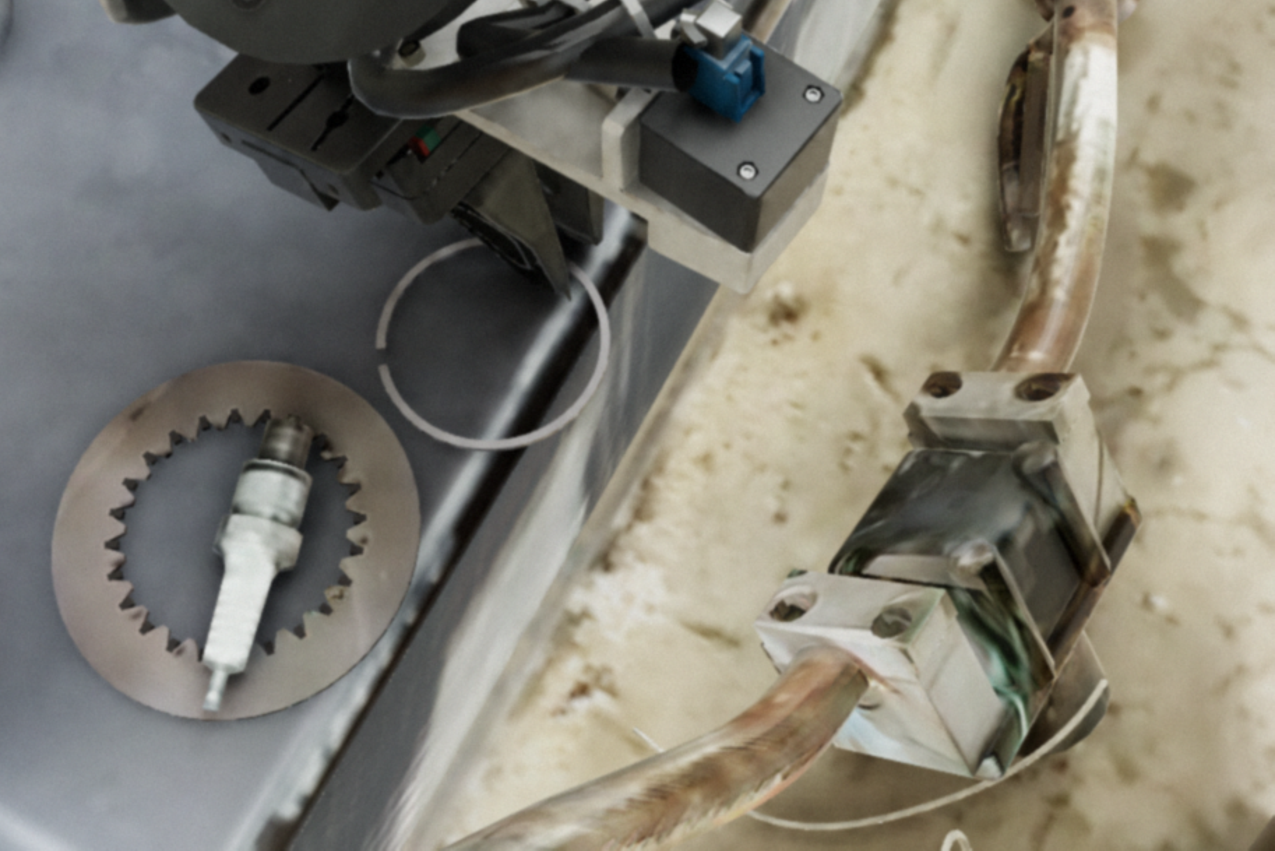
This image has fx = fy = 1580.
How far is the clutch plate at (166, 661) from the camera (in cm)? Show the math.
Physical size ≈ 9.7 cm
Edge pixels: (100, 676), (371, 405)
Size in pixels = sqrt((371 - 100)^2 + (676 - 405)^2) = 383 px
Distance = focal length * physical size / size in pixels = 1580 * 9.7 / 383 = 40.0 cm
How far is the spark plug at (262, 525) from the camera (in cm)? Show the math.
Physical size ≈ 7.7 cm
Edge pixels: (209, 711), (294, 415)
Size in pixels = sqrt((294 - 209)^2 + (711 - 415)^2) = 308 px
Distance = focal length * physical size / size in pixels = 1580 * 7.7 / 308 = 39.5 cm
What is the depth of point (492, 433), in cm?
42.2
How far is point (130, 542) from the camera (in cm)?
41.4
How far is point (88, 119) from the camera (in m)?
0.470
